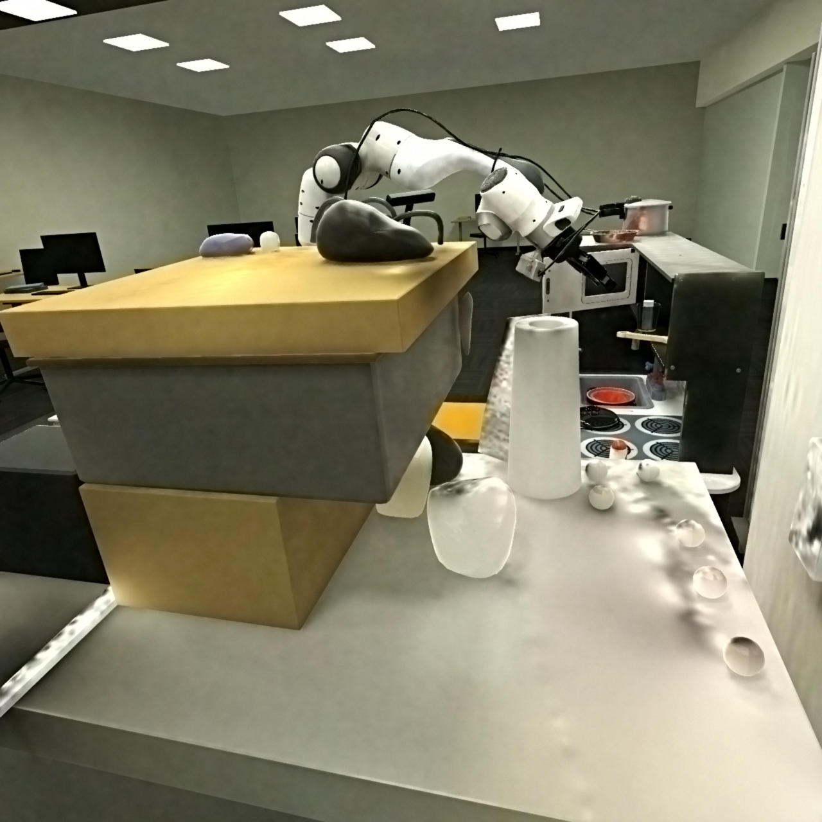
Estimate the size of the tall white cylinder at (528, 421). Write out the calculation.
True size ≈ 20.3 cm
Edges: (526, 316), (530, 497)
Size in the image = √((530 - 526)² + (497 - 316)²) = 181 px
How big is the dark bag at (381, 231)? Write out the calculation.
True size ≈ 9.5 cm
Edges: (316, 231), (419, 231)
Size in the image = 419 - 316 = 103 px
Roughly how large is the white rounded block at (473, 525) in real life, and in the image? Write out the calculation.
True size ≈ 9.2 cm
Edges: (467, 479), (480, 577)
Size in the image = √((480 - 467)² + (577 - 479)²) = 99 px
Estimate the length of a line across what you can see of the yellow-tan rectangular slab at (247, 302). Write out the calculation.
True size ≈ 35.0 cm
Edges: (7, 309), (453, 296)
Size in the image = √((453 - 7)² + (309 - 296)²) = 446 px
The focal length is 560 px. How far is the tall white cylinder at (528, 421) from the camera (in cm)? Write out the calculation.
Depth = focal length × true size / size in the image = 560 × 20.3 / 181 = 62.8 cm
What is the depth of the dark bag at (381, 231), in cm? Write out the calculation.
Depth = focal length × true size / size in the image = 560 × 9.5 / 103 = 51.7 cm
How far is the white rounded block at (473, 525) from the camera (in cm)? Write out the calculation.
Depth = focal length × true size / size in the image = 560 × 9.2 / 99 = 52.0 cm
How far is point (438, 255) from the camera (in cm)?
53.6
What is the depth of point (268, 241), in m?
0.65
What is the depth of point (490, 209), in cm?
118.5
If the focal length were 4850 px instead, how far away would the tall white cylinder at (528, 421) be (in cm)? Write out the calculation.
Depth = focal length × true size / size in the image = 4850 × 20.3 / 181 = 544.0 cm
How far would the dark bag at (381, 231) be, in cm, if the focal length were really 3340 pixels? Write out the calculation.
Depth = focal length × true size / size in the image = 3340 × 9.5 / 103 = 308.1 cm
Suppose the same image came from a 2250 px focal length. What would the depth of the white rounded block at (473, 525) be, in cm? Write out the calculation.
Depth = focal length × true size / size in the image = 2250 × 9.2 / 99 = 209.1 cm
